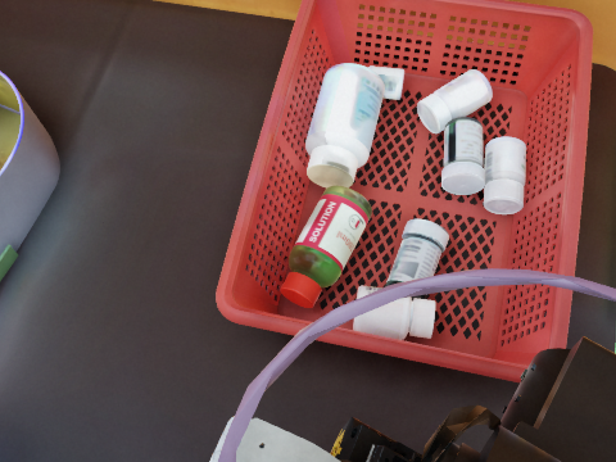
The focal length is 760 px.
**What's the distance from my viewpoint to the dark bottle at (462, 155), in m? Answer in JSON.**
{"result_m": 0.591}

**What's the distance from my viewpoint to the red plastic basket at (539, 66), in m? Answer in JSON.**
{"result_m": 0.628}

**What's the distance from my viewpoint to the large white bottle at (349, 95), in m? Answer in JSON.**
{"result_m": 0.595}

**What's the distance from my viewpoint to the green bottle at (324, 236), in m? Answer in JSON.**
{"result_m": 0.555}

